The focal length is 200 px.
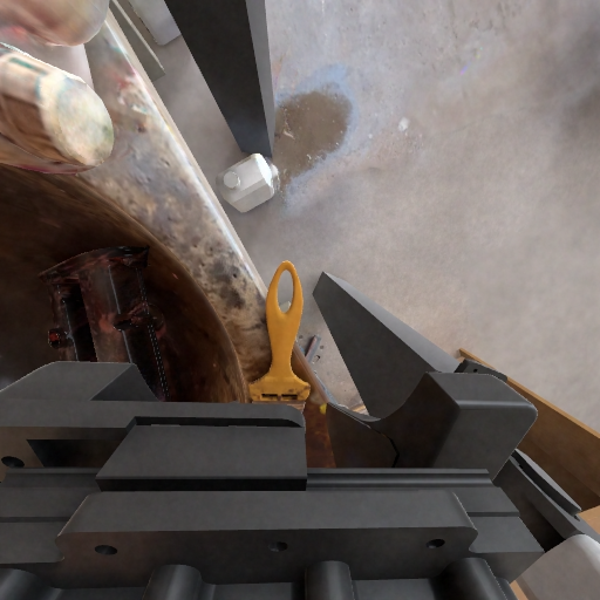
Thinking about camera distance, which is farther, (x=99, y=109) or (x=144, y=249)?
(x=144, y=249)

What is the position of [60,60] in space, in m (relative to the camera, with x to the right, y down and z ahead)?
(-0.147, -0.147, 0.124)

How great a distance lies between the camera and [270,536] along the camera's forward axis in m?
0.024

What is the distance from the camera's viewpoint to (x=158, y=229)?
197 mm

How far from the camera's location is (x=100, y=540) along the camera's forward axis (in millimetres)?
23

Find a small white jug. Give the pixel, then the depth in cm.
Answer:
(250, 176), 71.0 cm

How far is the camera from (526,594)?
151 millimetres

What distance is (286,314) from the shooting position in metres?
0.219

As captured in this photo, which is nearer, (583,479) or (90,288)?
(90,288)

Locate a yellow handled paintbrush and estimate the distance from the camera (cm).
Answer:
(268,383), 24.5 cm

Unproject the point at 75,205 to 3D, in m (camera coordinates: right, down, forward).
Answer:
(-0.333, -0.140, 0.300)

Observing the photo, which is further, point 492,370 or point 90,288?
point 90,288

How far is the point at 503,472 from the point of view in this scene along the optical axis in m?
0.194

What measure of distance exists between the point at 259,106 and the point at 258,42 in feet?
0.482

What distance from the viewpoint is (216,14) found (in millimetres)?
347

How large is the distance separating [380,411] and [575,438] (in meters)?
1.162

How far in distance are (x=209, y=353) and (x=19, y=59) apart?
46.0cm

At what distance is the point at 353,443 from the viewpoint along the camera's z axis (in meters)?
0.094

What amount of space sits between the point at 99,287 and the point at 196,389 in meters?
0.291
